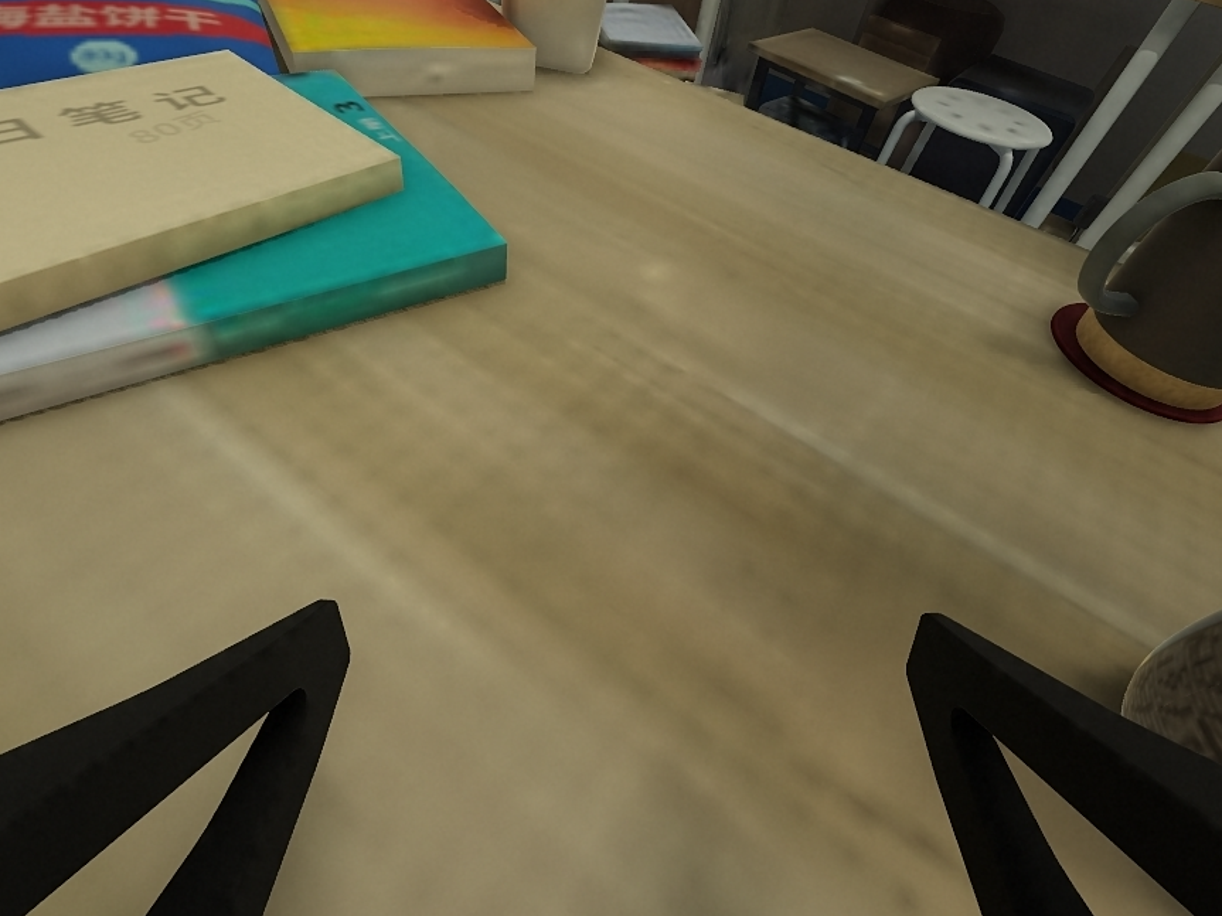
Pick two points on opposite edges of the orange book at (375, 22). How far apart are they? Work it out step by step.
Actual size ≈ 16.1 cm
Edges: (266, 17), (516, 29)
Apparent size = √((516 - 266)² + (29 - 17)²) = 250 px
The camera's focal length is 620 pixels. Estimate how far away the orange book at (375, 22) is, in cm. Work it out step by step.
Depth = focal length · actual size / apparent size = 620 · 16.1 / 250 = 39.9 cm
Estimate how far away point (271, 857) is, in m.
0.090
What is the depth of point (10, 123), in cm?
25.1
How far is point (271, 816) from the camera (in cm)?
9.0
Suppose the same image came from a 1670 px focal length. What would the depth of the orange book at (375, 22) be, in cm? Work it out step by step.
Depth = focal length · actual size / apparent size = 1670 · 16.1 / 250 = 107.5 cm
